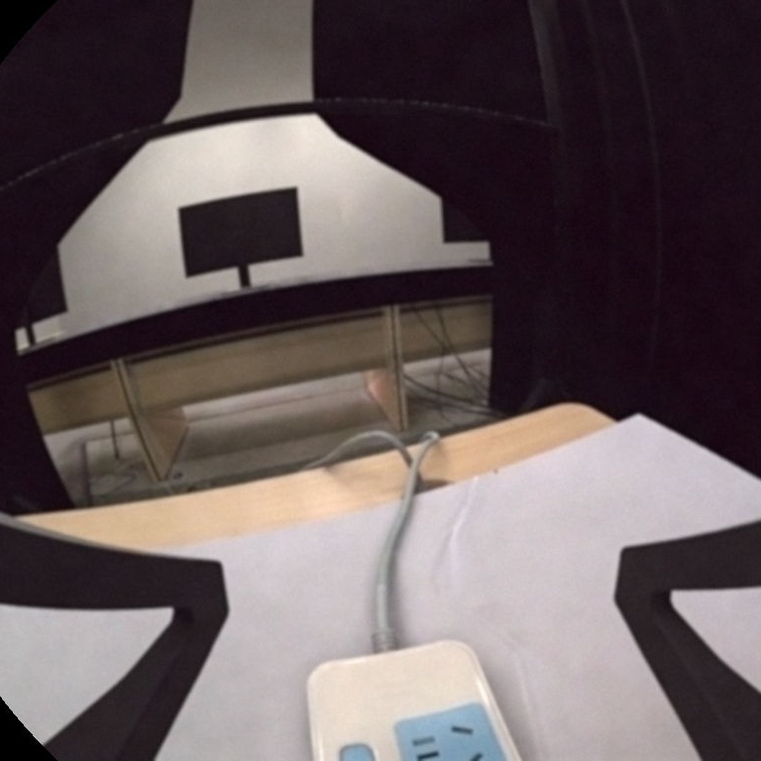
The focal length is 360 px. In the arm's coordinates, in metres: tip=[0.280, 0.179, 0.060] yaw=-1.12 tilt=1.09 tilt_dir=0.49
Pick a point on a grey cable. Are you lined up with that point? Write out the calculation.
Grey cable: at (368, 435)
Where the gripper would land, going straight down: (434, 708)
Gap right in the picture ≈ -0.052 m
Gap up in the picture ≈ 0.231 m
Picture right, in the arm's axes = (cos(yaw), sin(yaw)) = (cos(-1.12), sin(-1.12)) = (0.436, -0.900)
Picture up, in the arm's axes = (-sin(yaw), cos(yaw)) = (0.900, 0.436)
Move = gap right * picture right + gap up * picture up = -0.052 * (0.436, -0.900) + 0.231 * (0.900, 0.436) = (0.185, 0.148) m
Target = tip + move = (0.280, 0.179) + (0.185, 0.148) = (0.465, 0.327) m
Distance to move = sqrt(0.185^2 + 0.148^2) = 0.237 m
Lined up (within 0.02 m)? 0.237 >= 0.02, so no
